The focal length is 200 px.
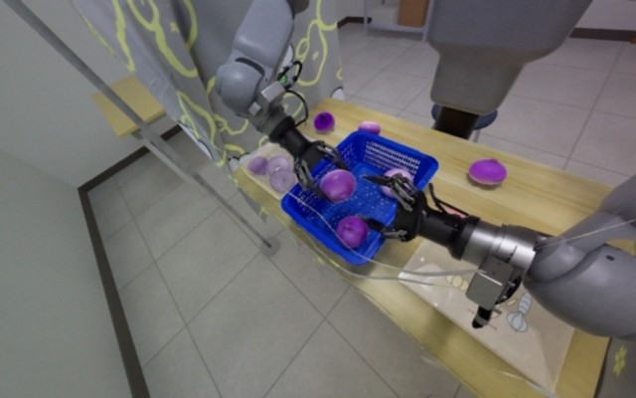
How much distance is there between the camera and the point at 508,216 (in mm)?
500

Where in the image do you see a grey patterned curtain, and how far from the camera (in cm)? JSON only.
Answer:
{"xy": [166, 95], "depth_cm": 45.6}

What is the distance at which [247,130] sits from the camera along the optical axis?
757 millimetres

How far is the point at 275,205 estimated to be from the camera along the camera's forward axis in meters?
0.655

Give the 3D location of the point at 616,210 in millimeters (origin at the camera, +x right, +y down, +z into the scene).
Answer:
(285, 11, 192)

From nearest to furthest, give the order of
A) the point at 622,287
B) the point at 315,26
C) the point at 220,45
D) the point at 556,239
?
1. the point at 622,287
2. the point at 556,239
3. the point at 220,45
4. the point at 315,26

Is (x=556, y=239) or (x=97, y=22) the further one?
(x=97, y=22)

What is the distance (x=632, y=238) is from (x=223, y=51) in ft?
2.730

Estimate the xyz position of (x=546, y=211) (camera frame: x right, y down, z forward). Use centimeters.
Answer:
(55.5, 3.0, 49.0)

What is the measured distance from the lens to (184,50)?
19.85 inches

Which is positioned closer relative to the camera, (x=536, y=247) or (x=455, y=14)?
(x=536, y=247)

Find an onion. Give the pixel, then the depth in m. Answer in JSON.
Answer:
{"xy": [335, 181], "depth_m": 0.414}

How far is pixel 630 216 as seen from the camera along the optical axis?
184 mm

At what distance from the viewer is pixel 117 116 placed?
129.0 centimetres

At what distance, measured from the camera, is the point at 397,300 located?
0.445 m

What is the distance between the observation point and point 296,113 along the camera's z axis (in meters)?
0.900

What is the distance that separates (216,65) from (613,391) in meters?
1.044

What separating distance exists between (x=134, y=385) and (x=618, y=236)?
1.750 m

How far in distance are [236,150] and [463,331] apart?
83.0 cm
